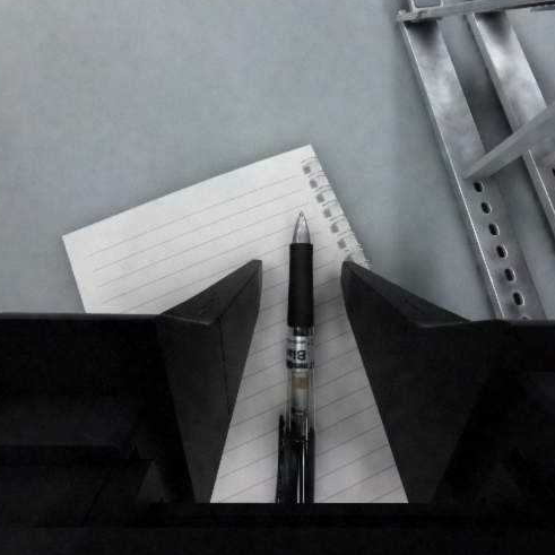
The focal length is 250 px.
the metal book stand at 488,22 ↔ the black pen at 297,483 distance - 26.3 cm
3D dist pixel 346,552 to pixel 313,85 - 17.8 cm
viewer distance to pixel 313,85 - 13.3 cm
